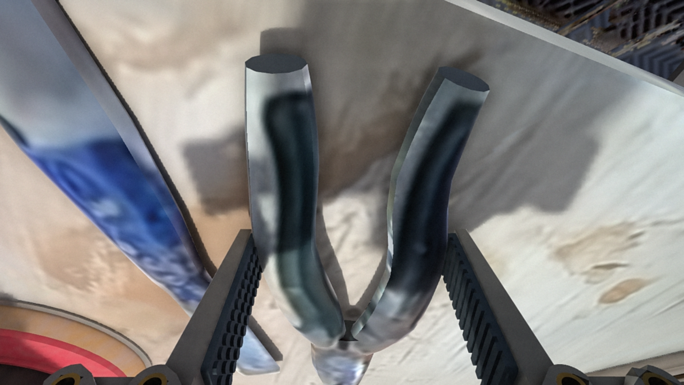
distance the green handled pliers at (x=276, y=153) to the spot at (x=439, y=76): 4.7 cm
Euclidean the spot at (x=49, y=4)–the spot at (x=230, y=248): 8.2 cm
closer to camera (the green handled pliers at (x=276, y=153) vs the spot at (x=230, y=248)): the green handled pliers at (x=276, y=153)
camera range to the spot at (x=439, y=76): 8.7 cm
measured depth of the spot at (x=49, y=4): 8.7 cm
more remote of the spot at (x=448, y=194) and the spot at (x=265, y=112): the spot at (x=448, y=194)
